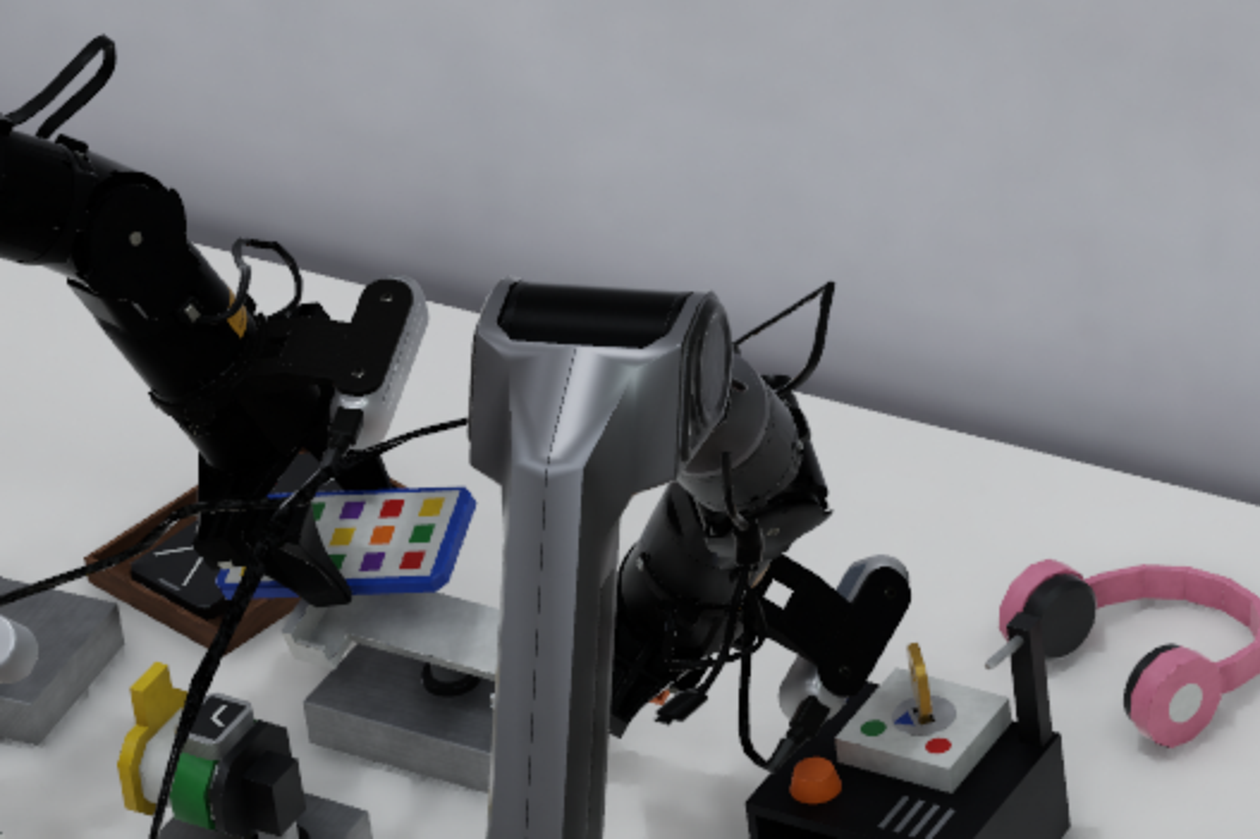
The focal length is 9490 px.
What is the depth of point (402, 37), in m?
4.735
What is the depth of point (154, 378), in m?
4.326
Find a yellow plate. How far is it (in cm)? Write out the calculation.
Location: (161, 691)
Edges: (125, 807), (165, 665)
Size in the image = √((165 - 125)² + (807 - 665)²) = 148 px
Physical size ≈ 6.9 cm
Distance = focal length · physical size / size in the image = 9490 · 6.9 / 148 = 442.4 cm
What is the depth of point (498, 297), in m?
3.931
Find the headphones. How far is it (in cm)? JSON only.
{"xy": [1155, 703], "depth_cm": 439.1}
